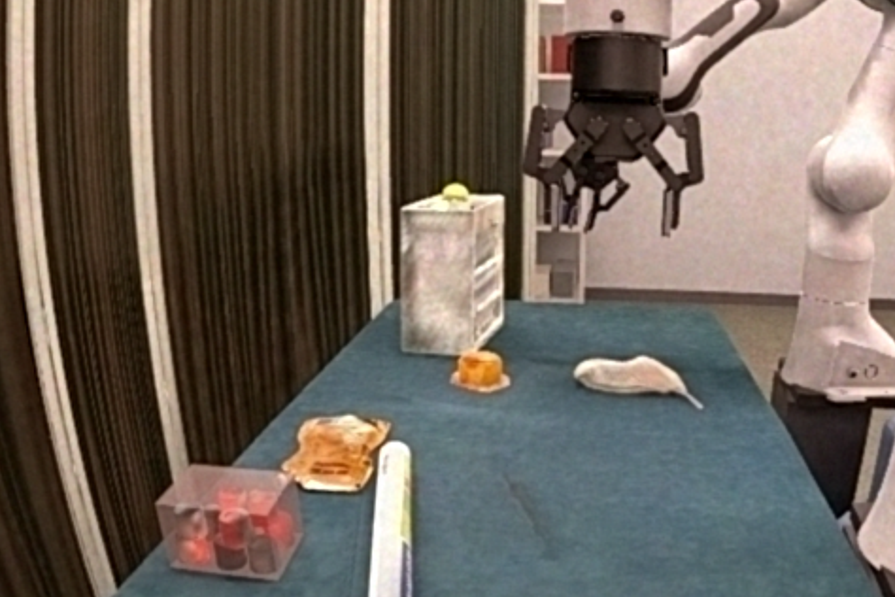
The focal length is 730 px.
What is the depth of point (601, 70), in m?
0.538
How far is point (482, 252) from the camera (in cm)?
129.4
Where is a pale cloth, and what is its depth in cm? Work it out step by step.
Pixel: (622, 382)
Endpoints: (579, 365), (683, 385)
Size in pixels = sqrt((683 - 579)^2 + (385 - 365)^2) = 106 px
Physical size: about 16.1 cm
Distance from the camera = focal length * physical size / size in pixels = 730 * 16.1 / 106 = 110.9 cm
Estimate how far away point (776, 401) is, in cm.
116.1
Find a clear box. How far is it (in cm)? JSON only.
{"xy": [210, 499], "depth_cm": 62.4}
